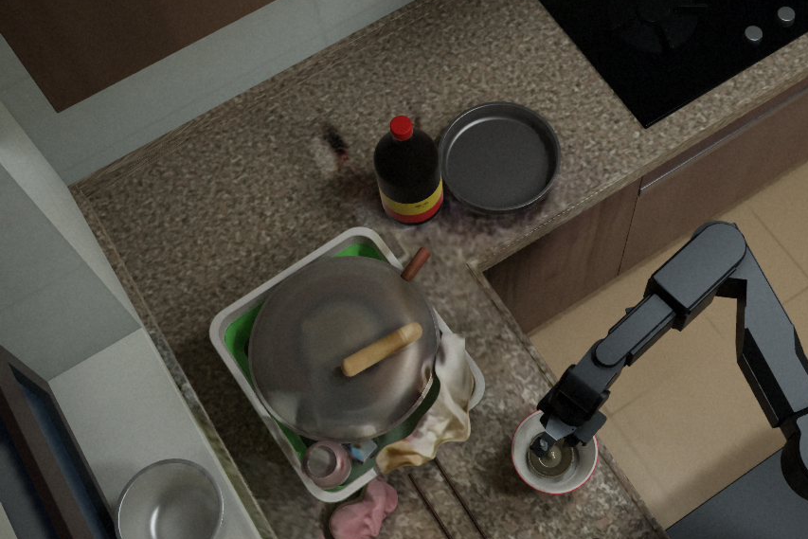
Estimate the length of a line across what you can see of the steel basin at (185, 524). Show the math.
Real span ≈ 17.5 cm
Opposite edges: (114, 513), (223, 513)
Span in the image = 223 - 114 = 109 px
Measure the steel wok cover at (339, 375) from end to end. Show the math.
Real span ≈ 33.9 cm
Opposite edges: (330, 441), (356, 255)
Span in the image = √((356 - 330)² + (441 - 255)²) = 188 px
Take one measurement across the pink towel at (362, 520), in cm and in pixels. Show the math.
Real span ≈ 7.9 cm
Opposite edges: (347, 502), (375, 536)
Span in the image = √((375 - 347)² + (536 - 502)²) = 44 px
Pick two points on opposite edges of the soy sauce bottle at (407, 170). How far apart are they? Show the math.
Real span ≈ 12.3 cm
Opposite edges: (376, 177), (440, 164)
Span in the image = √((440 - 376)² + (177 - 164)²) = 65 px
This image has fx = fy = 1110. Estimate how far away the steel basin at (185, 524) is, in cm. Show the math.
Depth = focal length · real span / span in the image = 1110 · 17.5 / 109 = 178.2 cm
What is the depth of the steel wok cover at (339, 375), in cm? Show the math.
Depth = focal length · real span / span in the image = 1110 · 33.9 / 188 = 200.2 cm
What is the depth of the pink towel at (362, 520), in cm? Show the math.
Depth = focal length · real span / span in the image = 1110 · 7.9 / 44 = 199.3 cm
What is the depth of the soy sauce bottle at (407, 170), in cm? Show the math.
Depth = focal length · real span / span in the image = 1110 · 12.3 / 65 = 210.0 cm
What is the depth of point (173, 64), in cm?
212.7
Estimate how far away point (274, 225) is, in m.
2.24
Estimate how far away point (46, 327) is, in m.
1.86
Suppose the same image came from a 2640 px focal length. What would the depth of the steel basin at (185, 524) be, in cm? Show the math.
Depth = focal length · real span / span in the image = 2640 · 17.5 / 109 = 423.9 cm
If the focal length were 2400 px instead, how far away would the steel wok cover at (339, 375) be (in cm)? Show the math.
Depth = focal length · real span / span in the image = 2400 · 33.9 / 188 = 432.8 cm
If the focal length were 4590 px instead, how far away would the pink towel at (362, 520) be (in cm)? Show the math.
Depth = focal length · real span / span in the image = 4590 · 7.9 / 44 = 824.1 cm
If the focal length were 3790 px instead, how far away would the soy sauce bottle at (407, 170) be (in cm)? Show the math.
Depth = focal length · real span / span in the image = 3790 · 12.3 / 65 = 717.2 cm
